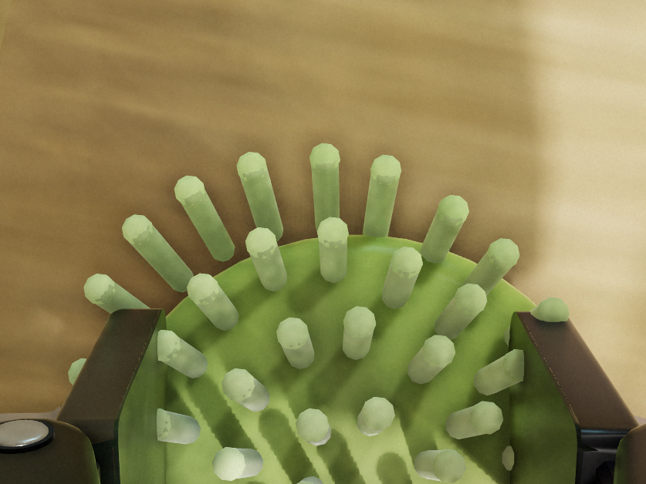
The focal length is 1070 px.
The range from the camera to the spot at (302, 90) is 163 mm.
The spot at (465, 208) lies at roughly 129 mm from the camera.
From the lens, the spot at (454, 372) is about 133 mm away.
